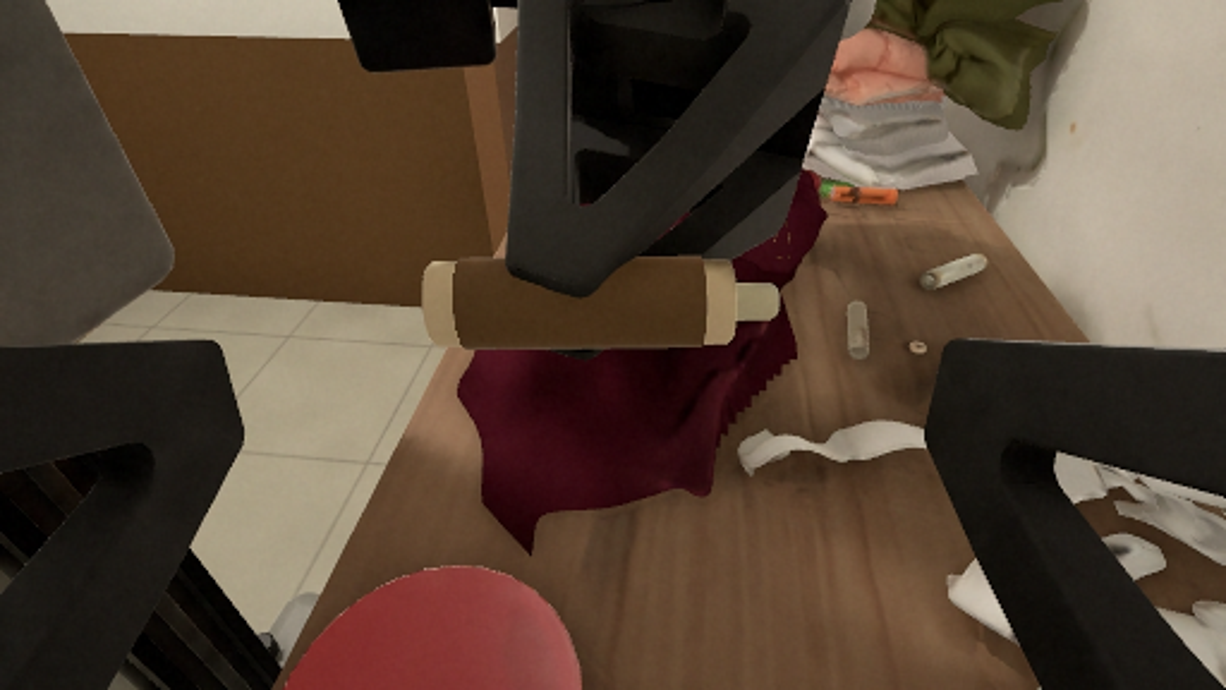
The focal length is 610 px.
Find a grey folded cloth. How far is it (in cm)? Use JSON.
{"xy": [868, 132], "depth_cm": 58.5}
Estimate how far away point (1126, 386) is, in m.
0.048
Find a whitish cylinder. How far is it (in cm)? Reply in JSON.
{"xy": [856, 329], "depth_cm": 41.2}
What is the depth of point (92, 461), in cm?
45.9
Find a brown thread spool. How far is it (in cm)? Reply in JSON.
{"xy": [630, 312], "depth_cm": 9.8}
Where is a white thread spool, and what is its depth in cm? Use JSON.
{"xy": [949, 271], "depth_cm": 46.6}
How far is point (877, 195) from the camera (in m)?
0.574
